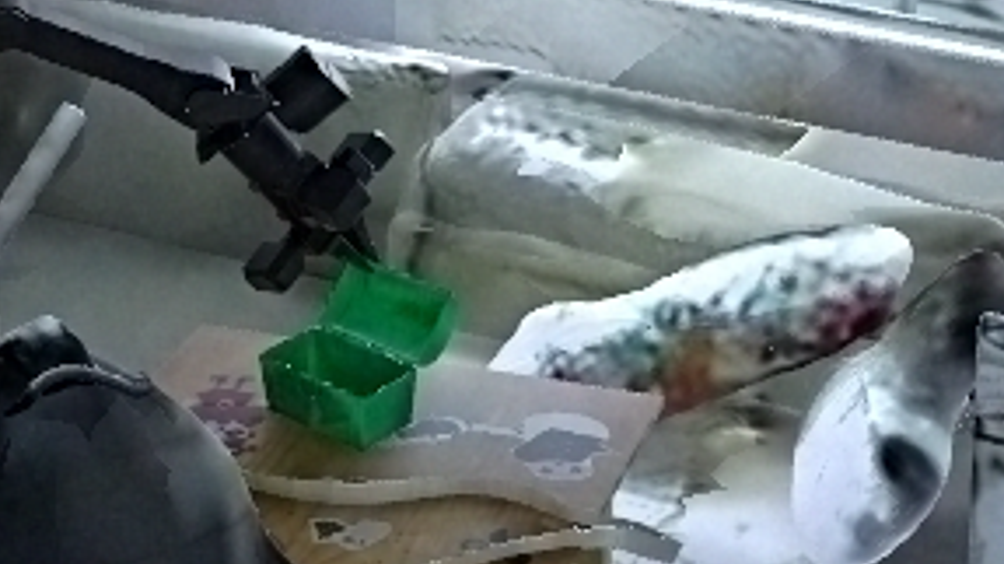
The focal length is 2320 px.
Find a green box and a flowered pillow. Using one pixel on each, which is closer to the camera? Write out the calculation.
Green box: at (386, 306), depth ~ 228.6 cm
Flowered pillow: at (802, 296), depth ~ 318.6 cm
Comparison: 228.6 < 318.6
Closer: green box
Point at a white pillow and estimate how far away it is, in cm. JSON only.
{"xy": [844, 460], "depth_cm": 289.3}
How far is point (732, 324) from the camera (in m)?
3.180
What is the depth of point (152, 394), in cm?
138.8
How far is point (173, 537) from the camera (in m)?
1.388
